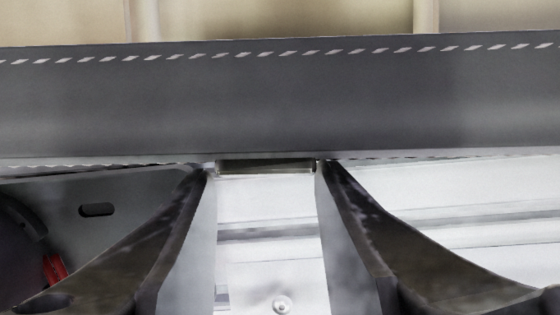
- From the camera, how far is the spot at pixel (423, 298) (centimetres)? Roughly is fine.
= 7
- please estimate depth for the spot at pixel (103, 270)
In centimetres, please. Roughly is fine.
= 9
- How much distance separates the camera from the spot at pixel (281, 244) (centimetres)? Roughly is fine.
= 28
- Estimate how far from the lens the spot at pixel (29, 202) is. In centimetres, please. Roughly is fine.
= 26
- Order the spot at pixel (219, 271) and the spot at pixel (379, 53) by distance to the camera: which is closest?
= spot at pixel (379, 53)
